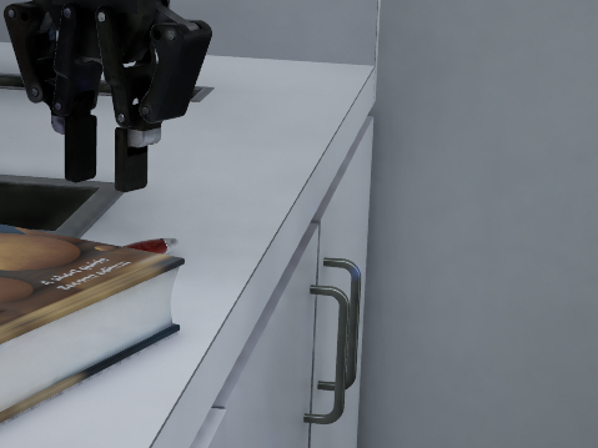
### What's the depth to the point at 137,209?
4.5 feet.

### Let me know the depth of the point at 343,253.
5.9 feet.

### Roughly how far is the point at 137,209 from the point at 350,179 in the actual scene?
1.5 feet.

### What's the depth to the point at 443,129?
6.6 feet.

